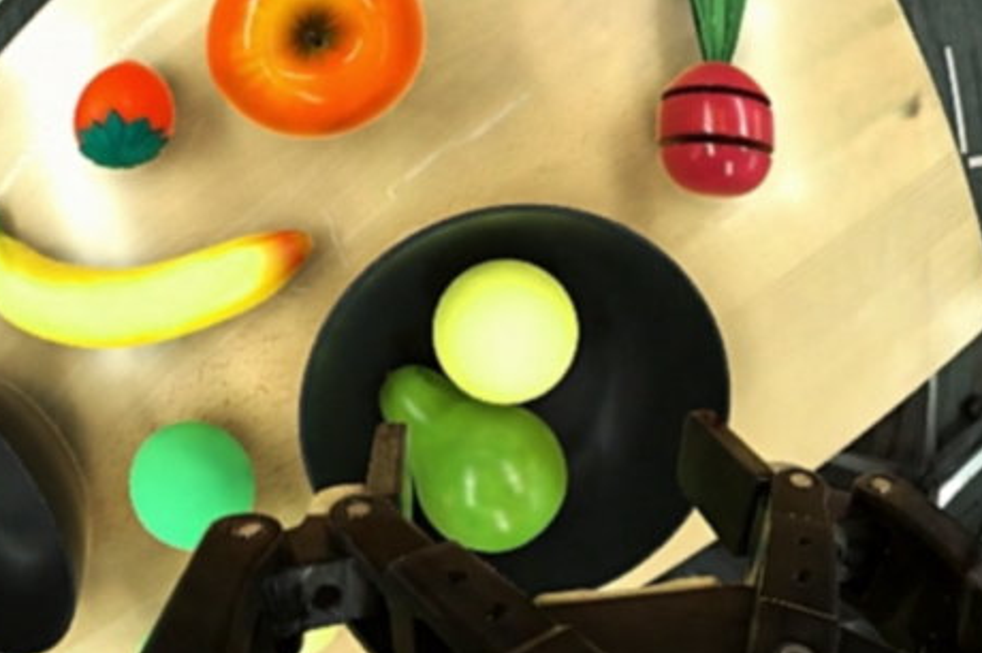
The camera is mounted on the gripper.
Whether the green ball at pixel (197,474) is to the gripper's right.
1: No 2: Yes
1: No
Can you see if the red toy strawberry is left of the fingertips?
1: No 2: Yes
2: Yes
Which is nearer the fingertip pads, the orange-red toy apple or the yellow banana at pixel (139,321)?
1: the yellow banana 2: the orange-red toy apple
2: the orange-red toy apple
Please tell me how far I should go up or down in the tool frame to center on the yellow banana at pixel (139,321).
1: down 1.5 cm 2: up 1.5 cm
2: up 1.5 cm
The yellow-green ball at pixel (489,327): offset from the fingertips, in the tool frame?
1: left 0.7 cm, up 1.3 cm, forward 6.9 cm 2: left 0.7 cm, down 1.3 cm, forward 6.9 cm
1: left 0.7 cm, up 1.3 cm, forward 6.9 cm
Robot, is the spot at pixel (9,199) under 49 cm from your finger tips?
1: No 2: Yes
2: Yes
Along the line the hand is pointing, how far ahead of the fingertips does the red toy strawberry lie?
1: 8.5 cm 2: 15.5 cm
1: 8.5 cm
